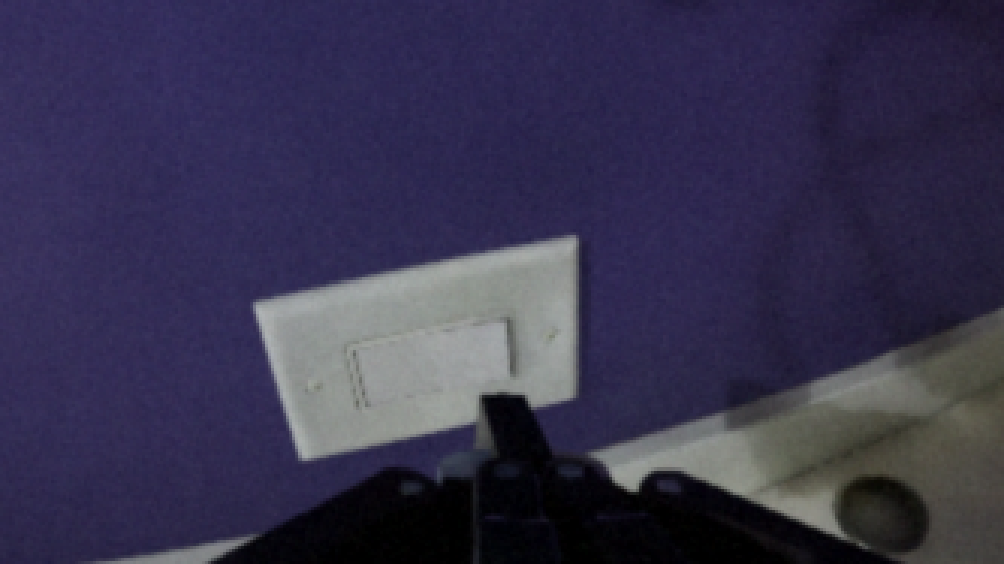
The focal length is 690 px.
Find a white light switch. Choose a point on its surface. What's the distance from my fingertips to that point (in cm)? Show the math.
Where the fingertips would meet: at (496, 432), depth ≈ 17.2 cm
White light switch: at (486, 285), depth ≈ 25.8 cm
Forward = object depth − fingertip depth = 25.8 − 17.2 = 8.6 cm
Right of the fingertips ≈ 0.7 cm
Down from the fingertips ≈ -4.2 cm
Total distance = √(forward² + right² + down²) = √(8.6² + 0.7² + (-4.2)²) = 9.6 cm
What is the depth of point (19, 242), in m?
0.217
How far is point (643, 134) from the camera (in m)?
0.245
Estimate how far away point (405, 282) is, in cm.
25.2
